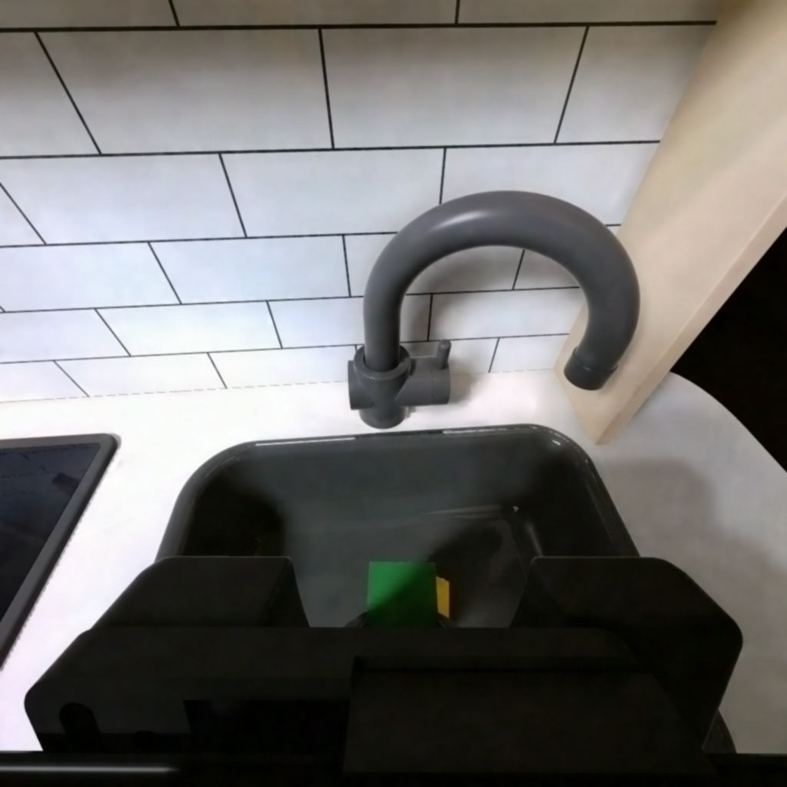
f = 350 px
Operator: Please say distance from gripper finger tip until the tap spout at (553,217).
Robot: Around 164mm
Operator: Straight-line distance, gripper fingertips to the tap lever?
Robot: Around 125mm
